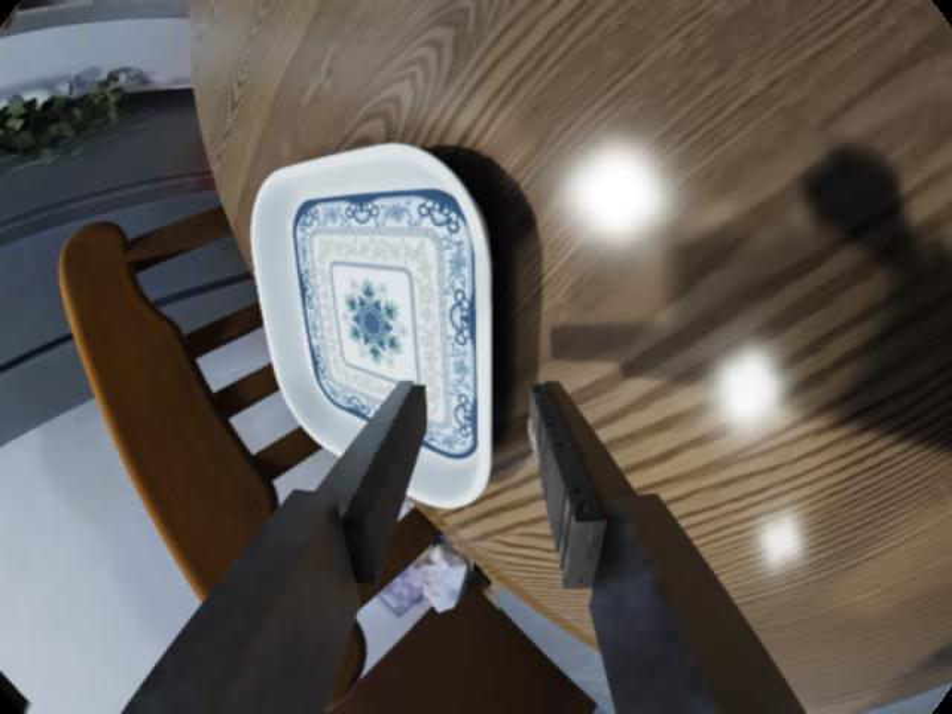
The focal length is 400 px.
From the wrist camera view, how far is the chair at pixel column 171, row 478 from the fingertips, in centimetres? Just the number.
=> 27.9
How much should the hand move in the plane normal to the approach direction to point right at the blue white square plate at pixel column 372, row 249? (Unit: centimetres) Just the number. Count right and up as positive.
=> (-4.6, 4.0)
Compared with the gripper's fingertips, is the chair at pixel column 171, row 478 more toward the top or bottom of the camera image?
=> bottom
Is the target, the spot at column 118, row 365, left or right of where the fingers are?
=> left
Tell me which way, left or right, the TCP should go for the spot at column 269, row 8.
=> left
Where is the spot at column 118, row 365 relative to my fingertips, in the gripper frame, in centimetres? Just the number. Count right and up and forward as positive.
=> (-30.6, -3.1, 13.5)
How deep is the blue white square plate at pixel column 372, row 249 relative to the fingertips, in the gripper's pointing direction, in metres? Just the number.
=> 0.076
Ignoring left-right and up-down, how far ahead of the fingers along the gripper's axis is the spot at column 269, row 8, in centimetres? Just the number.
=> 10.4
